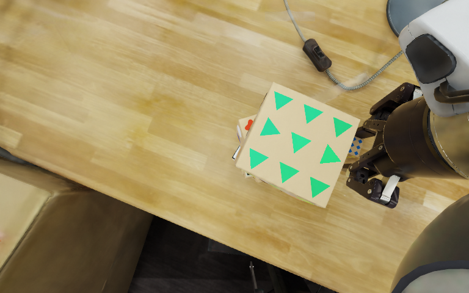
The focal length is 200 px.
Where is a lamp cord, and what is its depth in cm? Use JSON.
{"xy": [376, 75], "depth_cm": 33.5}
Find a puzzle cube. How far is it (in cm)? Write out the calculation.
Location: (297, 163)
Opposite edges: (251, 125), (343, 165)
Size in pixels = sqrt((343 - 251)^2 + (165 - 125)^2) = 100 px
True size: about 5.6 cm
Distance from the camera = focal length * true size / size in pixels = 200 * 5.6 / 100 = 11.2 cm
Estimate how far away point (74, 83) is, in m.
0.356
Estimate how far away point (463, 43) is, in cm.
11.3
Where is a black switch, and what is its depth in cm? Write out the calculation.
Location: (311, 52)
Opposite edges: (305, 41), (327, 69)
Size in pixels = sqrt((327 - 305)^2 + (69 - 41)^2) = 36 px
True size: about 6.1 cm
Distance from the camera = focal length * true size / size in pixels = 200 * 6.1 / 36 = 33.9 cm
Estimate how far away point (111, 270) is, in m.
0.643
